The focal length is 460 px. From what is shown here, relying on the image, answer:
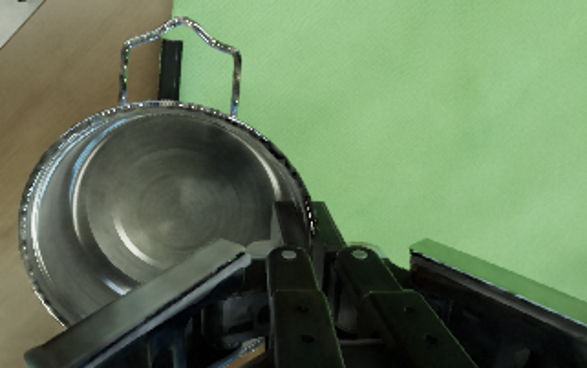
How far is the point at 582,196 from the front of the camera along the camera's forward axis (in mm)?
274

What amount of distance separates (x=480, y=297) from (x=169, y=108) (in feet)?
0.313

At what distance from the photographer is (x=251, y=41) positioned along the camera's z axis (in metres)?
0.213

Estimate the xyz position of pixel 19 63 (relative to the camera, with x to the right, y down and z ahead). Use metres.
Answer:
(-0.130, -0.057, 0.199)

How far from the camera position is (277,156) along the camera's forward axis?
141 millimetres

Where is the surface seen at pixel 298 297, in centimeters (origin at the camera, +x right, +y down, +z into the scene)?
(0.0, 2.4, 10.1)

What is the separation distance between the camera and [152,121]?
16.2 cm

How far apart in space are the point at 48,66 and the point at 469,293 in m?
0.196

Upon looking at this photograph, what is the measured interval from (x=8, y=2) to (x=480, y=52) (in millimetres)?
888

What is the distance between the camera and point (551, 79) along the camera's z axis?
24.4cm

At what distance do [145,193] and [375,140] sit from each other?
123 mm

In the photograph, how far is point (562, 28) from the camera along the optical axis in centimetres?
23.6

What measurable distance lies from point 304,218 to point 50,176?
0.279ft

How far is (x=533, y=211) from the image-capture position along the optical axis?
272 millimetres

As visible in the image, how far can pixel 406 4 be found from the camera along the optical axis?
219 millimetres

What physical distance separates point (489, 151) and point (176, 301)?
0.204 meters

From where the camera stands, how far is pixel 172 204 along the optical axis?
0.174m

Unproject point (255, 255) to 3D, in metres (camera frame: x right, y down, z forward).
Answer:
(-0.012, 0.021, 0.135)
